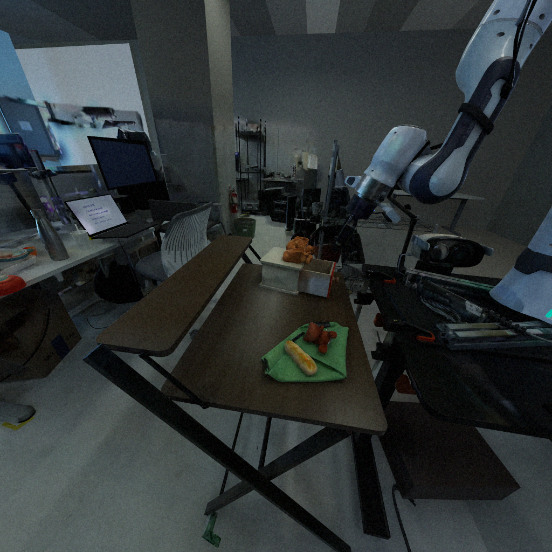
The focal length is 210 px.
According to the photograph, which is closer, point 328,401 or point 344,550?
point 328,401

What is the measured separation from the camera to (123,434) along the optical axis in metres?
0.955

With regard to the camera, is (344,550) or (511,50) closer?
(511,50)

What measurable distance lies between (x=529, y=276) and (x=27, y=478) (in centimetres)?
176.8

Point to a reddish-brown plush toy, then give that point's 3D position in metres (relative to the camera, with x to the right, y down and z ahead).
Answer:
[315, 335], at (0.098, 0.146, 0.516)

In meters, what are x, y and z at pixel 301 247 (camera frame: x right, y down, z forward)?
(0.087, -0.096, 0.708)

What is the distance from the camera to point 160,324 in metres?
0.412

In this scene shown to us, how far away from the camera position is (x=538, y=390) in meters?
0.390

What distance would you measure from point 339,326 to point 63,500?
3.889 ft

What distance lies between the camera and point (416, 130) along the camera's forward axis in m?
0.478

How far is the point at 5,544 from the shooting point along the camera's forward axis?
67.5cm

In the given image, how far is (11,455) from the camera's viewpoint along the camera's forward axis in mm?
868

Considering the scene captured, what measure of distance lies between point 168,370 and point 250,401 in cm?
106.9

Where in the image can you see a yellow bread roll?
[290,346]

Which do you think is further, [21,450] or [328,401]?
[21,450]

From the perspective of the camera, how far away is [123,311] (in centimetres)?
168.1

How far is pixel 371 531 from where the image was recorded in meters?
0.685

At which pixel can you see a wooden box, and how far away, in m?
[280,275], 0.739 m

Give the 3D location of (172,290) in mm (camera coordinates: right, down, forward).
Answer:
(-256, 37, 518)

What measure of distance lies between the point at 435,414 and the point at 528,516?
1.060 m
